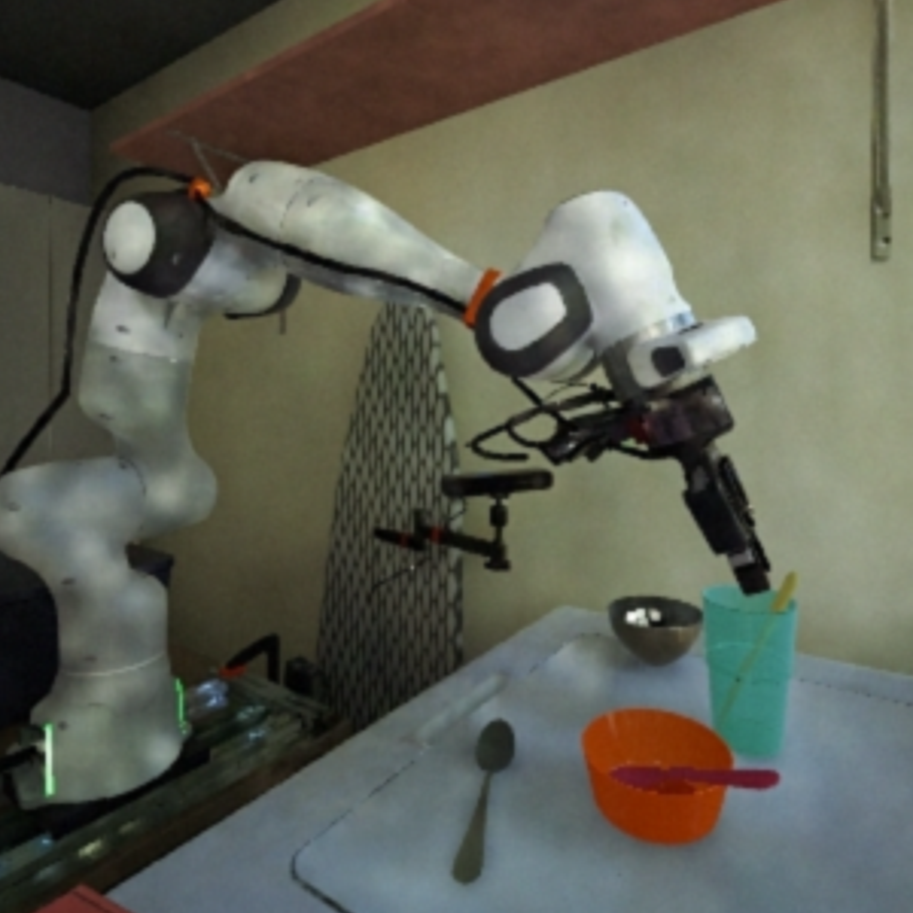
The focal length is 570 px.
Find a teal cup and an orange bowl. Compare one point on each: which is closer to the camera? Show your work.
Teal cup: pixel (765, 640), depth ≈ 52.0 cm
Orange bowl: pixel (677, 804), depth ≈ 40.9 cm
Compare the depths: 40.9 < 52.0
Answer: orange bowl
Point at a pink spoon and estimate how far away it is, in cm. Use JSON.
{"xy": [753, 780], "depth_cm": 39.4}
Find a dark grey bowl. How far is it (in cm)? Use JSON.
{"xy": [664, 649], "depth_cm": 68.8}
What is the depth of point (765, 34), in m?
0.83
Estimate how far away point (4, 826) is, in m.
0.65
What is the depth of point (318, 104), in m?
1.09
